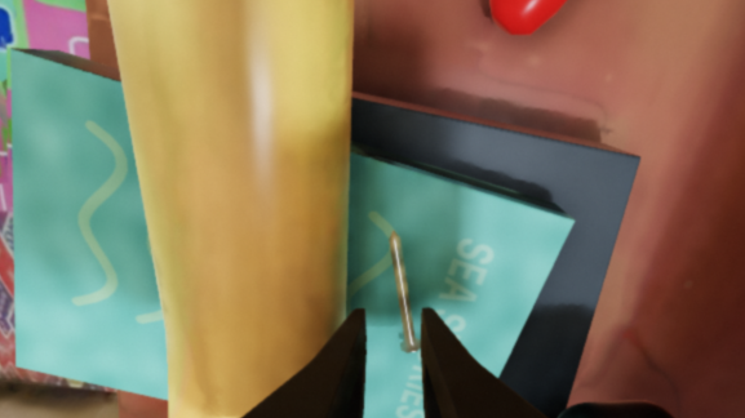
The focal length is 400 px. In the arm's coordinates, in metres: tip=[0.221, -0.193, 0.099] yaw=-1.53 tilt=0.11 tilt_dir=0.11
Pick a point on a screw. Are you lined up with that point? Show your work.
Screw: pixel (398, 263)
Where the gripper would land: (394, 281)
Gap right in the image ≈ 0.001 m
Gap up in the image ≈ 0.009 m
Image right, in the arm's axes = (cos(yaw), sin(yaw)) = (cos(-1.53), sin(-1.53)) = (0.041, -0.999)
Image up, in the arm's axes = (-sin(yaw), cos(yaw)) = (0.999, 0.041)
Move = gap right * image right + gap up * image up = 0.001 * (0.041, -0.999) + 0.009 * (0.999, 0.041) = (0.009, -0.001) m
Goal = tip + move = (0.221, -0.193) + (0.009, -0.001) = (0.230, -0.194) m
Length of the move = sqrt(0.009^2 + (-0.001)^2) = 0.009 m
Lined up (within 0.02 m)? 0.009 < 0.02, so yes
